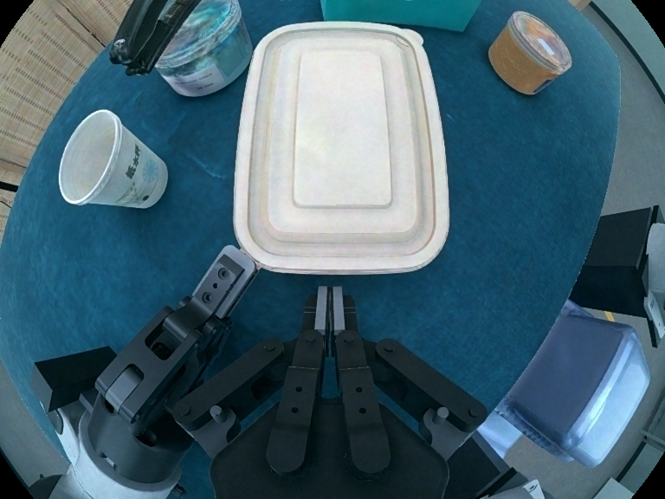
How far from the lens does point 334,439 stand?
3.01 inches

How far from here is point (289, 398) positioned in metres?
0.085

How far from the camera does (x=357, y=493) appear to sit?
59 millimetres

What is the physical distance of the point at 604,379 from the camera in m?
0.196

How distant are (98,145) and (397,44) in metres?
0.259

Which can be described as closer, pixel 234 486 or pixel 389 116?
pixel 234 486

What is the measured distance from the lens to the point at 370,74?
0.479 ft

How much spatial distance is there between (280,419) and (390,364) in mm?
51

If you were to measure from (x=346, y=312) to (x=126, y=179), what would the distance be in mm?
182

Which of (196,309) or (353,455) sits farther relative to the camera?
(196,309)

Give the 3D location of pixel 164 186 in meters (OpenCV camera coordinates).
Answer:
(-0.156, -0.058, 0.211)

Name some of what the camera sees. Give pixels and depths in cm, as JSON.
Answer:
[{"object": "clear round tub", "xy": [216, 69], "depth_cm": 18.6}, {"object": "white cup", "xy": [111, 165], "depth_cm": 13.0}, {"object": "black stapler", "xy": [157, 26], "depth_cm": 12.6}]

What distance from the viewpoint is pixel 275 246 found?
0.151 meters

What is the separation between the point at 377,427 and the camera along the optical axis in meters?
0.074

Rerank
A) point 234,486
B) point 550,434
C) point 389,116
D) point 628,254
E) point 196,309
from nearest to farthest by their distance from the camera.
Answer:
point 234,486
point 196,309
point 389,116
point 550,434
point 628,254

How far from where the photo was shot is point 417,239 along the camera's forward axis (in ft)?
0.496

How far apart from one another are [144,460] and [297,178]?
19.6 cm

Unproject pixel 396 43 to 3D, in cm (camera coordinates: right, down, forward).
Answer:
(4.8, -15.4, 15.5)
